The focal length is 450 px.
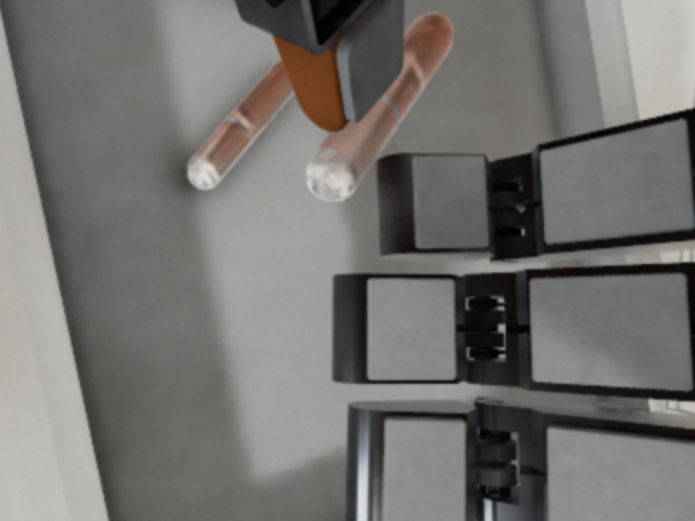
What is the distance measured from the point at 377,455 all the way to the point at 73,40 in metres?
0.195

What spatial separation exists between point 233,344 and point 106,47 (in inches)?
5.34

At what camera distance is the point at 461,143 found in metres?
0.278

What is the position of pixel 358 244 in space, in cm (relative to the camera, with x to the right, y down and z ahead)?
(0.6, -0.8, 23.8)

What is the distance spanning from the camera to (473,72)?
0.943 ft

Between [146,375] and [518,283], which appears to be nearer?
[518,283]

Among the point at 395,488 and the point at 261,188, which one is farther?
the point at 261,188

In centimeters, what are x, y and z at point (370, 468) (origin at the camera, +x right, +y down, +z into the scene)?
(0.6, 5.1, 10.9)

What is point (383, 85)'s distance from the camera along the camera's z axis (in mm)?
119

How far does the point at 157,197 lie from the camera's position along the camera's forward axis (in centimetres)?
19.4

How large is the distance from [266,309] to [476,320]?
0.369 ft

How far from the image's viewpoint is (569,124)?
31.3 cm

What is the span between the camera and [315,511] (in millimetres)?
214

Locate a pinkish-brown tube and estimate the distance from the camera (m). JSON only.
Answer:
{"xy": [334, 157], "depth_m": 0.119}

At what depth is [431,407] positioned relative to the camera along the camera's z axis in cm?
11.9

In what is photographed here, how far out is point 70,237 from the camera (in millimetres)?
177

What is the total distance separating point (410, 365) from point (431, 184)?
0.050 m
